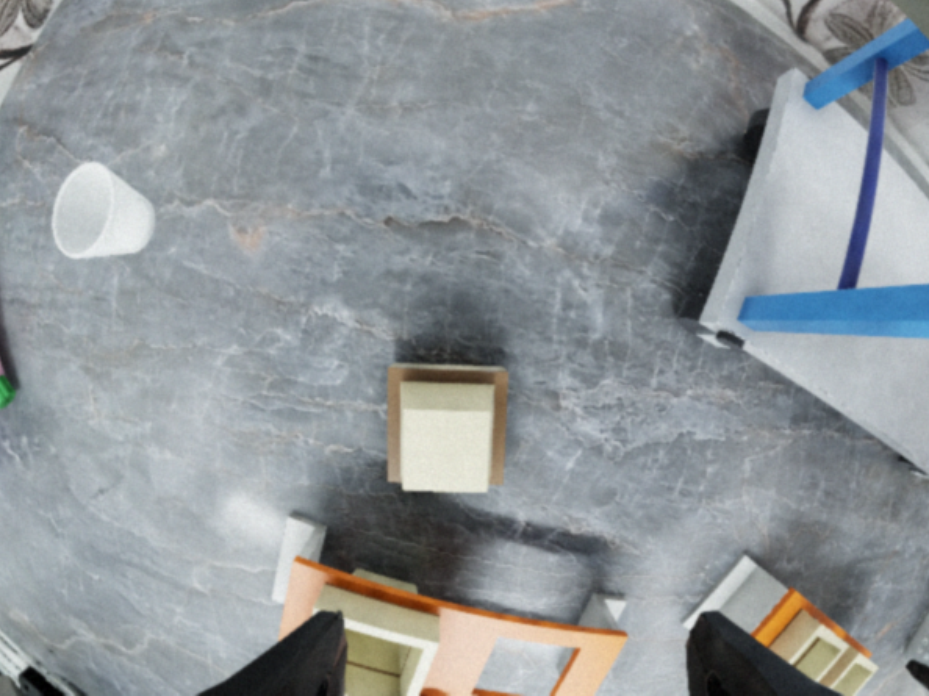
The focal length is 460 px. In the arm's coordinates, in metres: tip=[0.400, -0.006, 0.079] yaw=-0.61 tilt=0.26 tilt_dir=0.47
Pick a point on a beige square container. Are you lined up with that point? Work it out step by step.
Beige square container: pixel (459, 435)
Spot straight below the gripper: (484, 484)
Offset right in the picture ≈ -0.011 m
Offset up in the picture ≈ 0.031 m
Picture right, in the arm's axes = (cos(yaw), sin(yaw)) = (cos(-0.61), sin(-0.61)) = (0.820, -0.573)
Picture up, in the arm's axes = (-sin(yaw), cos(yaw)) = (0.573, 0.820)
Move = offset right * picture right + offset up * picture up = -0.011 * (0.820, -0.573) + 0.031 * (0.573, 0.820) = (0.009, 0.032) m
Goal = tip + move = (0.400, -0.006) + (0.009, 0.032) = (0.409, 0.026) m
Length of the move = sqrt(0.009^2 + 0.032^2) = 0.033 m
Lined up (within 0.02 m)? 0.033 >= 0.02, so no
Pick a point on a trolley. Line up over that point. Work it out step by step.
Trolley: pixel (810, 277)
Spot straight below the gripper: (484, 484)
Offset right in the picture ≈ 0.133 m
Offset up in the picture ≈ 0.088 m
Picture right, in the arm's axes = (cos(yaw), sin(yaw)) = (cos(-0.61), sin(-0.61)) = (0.820, -0.573)
Picture up, in the arm's axes = (-sin(yaw), cos(yaw)) = (0.573, 0.820)
Move = offset right * picture right + offset up * picture up = 0.133 * (0.820, -0.573) + 0.088 * (0.573, 0.820) = (0.159, -0.004) m
Goal = tip + move = (0.400, -0.006) + (0.159, -0.004) = (0.559, -0.010) m
Length of the move = sqrt(0.159^2 + (-0.004)^2) = 0.159 m
Lined up before moving (within 0.02 m)? 0.159 >= 0.02, so no
